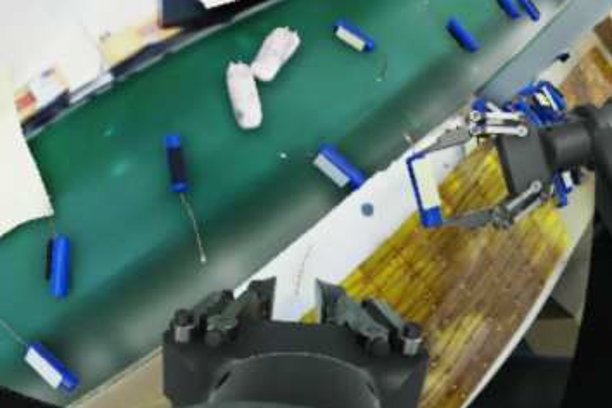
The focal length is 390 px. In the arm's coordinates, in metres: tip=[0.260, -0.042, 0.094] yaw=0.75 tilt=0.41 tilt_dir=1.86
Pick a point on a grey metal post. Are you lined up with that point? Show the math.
Grey metal post: at (590, 9)
Spot straight below the gripper: (261, 289)
Error right in the image ≈ 0.325 m
Error up in the image ≈ 0.285 m
Image right, in the arm's axes = (cos(yaw), sin(yaw)) = (cos(0.75), sin(0.75)) = (0.732, 0.682)
Image up, in the arm's axes = (-sin(yaw), cos(yaw)) = (-0.682, 0.732)
Move = error right × image right + error up × image up = 0.325 × (0.732, 0.682) + 0.285 × (-0.682, 0.732) = (0.044, 0.430) m
Goal = tip + move = (0.260, -0.042) + (0.044, 0.430) = (0.304, 0.388) m
Length of the move = √(0.044² + 0.430²) = 0.432 m
Lined up (within 0.02 m)? 0.432 ≥ 0.02, so no
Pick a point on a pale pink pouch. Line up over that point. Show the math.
Pale pink pouch: at (237, 73)
Spot straight below the gripper: (261, 289)
Error right in the image ≈ -0.052 m
Error up in the image ≈ 0.260 m
Image right, in the arm's axes = (cos(yaw), sin(yaw)) = (cos(0.75), sin(0.75)) = (0.732, 0.682)
Image up, in the arm's axes = (-sin(yaw), cos(yaw)) = (-0.682, 0.732)
Move = error right × image right + error up × image up = -0.052 × (0.732, 0.682) + 0.260 × (-0.682, 0.732) = (-0.215, 0.155) m
Goal = tip + move = (0.260, -0.042) + (-0.215, 0.155) = (0.045, 0.113) m
Length of the move = √((-0.215)² + 0.155²) = 0.265 m
Lined up before the move (within 0.02 m)? 0.265 ≥ 0.02, so no
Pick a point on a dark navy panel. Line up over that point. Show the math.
Dark navy panel: at (189, 2)
Spot straight below the gripper: (261, 289)
Error right in the image ≈ -0.132 m
Error up in the image ≈ 0.362 m
Image right, in the arm's axes = (cos(yaw), sin(yaw)) = (cos(0.75), sin(0.75)) = (0.732, 0.682)
Image up, in the arm's axes = (-sin(yaw), cos(yaw)) = (-0.682, 0.732)
Move = error right × image right + error up × image up = -0.132 × (0.732, 0.682) + 0.362 × (-0.682, 0.732) = (-0.344, 0.175) m
Goal = tip + move = (0.260, -0.042) + (-0.344, 0.175) = (-0.084, 0.133) m
Length of the move = √((-0.344)² + 0.175²) = 0.386 m
Lined up before the move (within 0.02 m)? 0.386 ≥ 0.02, so no
